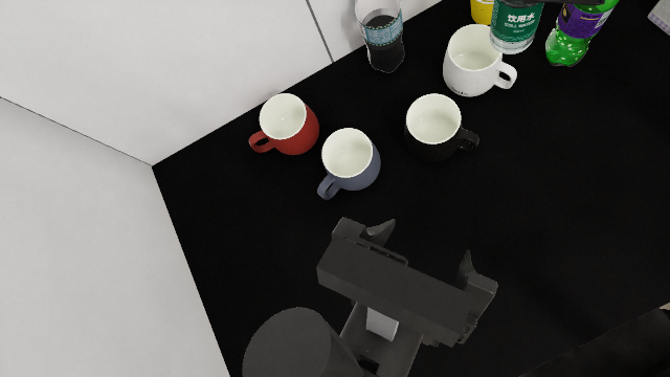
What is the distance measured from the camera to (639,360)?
108.8 cm

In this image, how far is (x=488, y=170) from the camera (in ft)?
2.369

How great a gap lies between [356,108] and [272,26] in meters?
0.211

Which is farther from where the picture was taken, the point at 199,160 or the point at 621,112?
the point at 199,160

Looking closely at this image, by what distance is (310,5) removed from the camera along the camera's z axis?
2.194 feet

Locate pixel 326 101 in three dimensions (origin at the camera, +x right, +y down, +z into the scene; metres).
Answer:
(-0.017, -0.163, 0.812)

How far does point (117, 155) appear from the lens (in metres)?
0.762

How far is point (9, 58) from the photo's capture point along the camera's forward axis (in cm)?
51.4

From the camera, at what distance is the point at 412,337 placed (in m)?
0.316

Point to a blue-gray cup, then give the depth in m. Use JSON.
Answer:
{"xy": [352, 148], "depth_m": 0.772}

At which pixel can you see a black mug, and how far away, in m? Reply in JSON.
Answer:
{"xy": [430, 136], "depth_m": 0.751}

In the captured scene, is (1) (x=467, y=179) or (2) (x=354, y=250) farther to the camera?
(1) (x=467, y=179)

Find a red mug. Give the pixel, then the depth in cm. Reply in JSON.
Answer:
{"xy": [282, 124], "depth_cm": 81.1}

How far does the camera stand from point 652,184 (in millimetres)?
666

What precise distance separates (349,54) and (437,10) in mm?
180

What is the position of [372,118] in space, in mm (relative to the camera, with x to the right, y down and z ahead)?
(67, -125, 785)

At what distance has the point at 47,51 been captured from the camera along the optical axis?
529 millimetres

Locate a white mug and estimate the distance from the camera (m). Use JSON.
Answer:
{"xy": [472, 60], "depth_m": 0.766}

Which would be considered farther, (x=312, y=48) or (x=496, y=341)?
(x=312, y=48)

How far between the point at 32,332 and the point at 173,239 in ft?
1.202

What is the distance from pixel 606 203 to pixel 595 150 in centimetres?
8.7

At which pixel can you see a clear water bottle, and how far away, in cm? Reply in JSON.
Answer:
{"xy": [514, 23], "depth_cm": 53.4}
